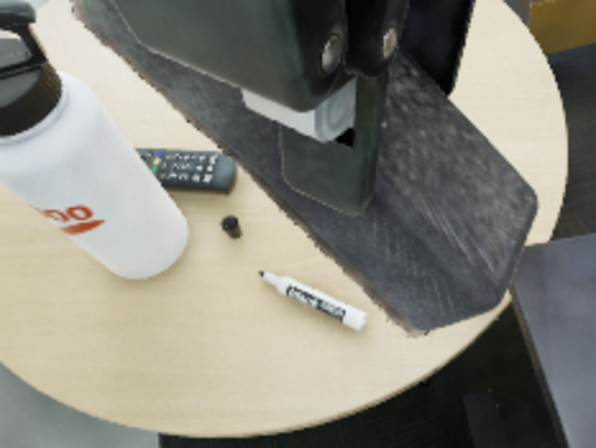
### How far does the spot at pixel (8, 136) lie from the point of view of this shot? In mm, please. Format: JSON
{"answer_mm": 345}

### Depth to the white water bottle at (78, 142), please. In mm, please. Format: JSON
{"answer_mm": 360}

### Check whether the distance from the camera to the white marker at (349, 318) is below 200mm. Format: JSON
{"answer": false}

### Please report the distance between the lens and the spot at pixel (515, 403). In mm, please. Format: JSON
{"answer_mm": 1001}

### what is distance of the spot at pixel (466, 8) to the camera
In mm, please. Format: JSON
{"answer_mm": 113}

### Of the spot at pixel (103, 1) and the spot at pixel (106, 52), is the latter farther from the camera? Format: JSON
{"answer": true}

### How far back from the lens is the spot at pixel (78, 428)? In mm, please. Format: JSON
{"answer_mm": 803}

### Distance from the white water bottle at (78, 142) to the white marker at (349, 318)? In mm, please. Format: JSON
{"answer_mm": 264}

